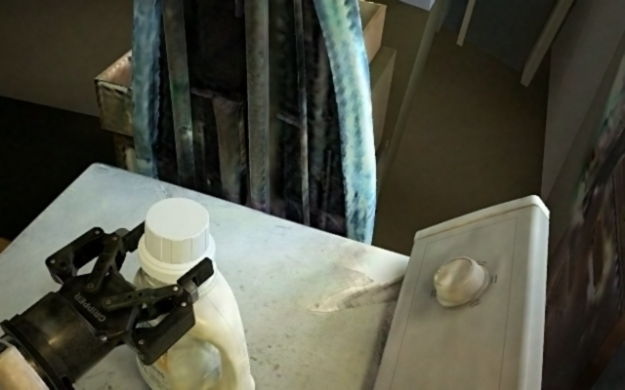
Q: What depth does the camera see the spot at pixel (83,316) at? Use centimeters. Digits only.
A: 56.8
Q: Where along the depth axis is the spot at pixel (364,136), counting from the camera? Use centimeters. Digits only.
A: 88.4
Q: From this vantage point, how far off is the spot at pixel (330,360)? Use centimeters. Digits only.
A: 79.7
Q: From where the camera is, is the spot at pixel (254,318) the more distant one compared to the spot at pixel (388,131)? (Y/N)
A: N
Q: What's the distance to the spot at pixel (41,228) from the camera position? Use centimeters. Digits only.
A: 90.4
